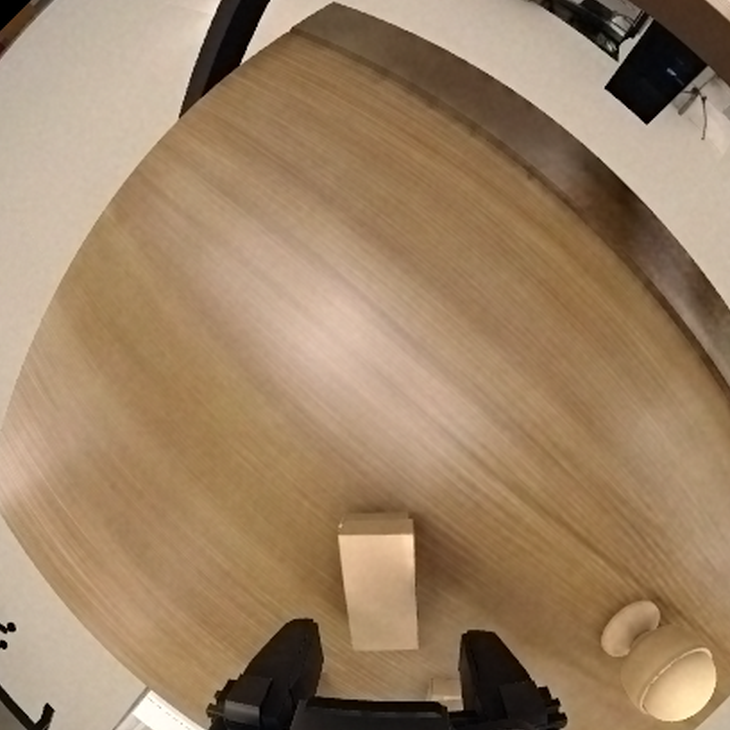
Find the gripper-frame vertical offset from the pointing axis to the light wooden egg cup @ column 619, row 636. [mm]
Answer:
down by 50 mm
In the image, to point at the surface at column 396, row 238, up or down for the end effector?
Answer:
up
tell me up or down in the wrist image to point at the surface at column 145, row 464
Answer:
up
how much distance between gripper fingers and the wooden block @ column 378, row 611
[mm]
Answer:
22 mm
How big is the sideways gap from the hand to the light wooden egg cup @ column 619, row 636, and which way in mm?
Answer:
right by 130 mm
What's the lateral misalignment of the surface at column 254, row 571 relative to the jaws in mm?
Answer:
left by 72 mm
Would moving the gripper 60 mm in its pointing direction leave it still before the light wooden egg cup @ column 619, row 636?
Answer:
no
Looking at this frame, should the TCP go left to align with the surface at column 145, row 464?
Answer:
yes
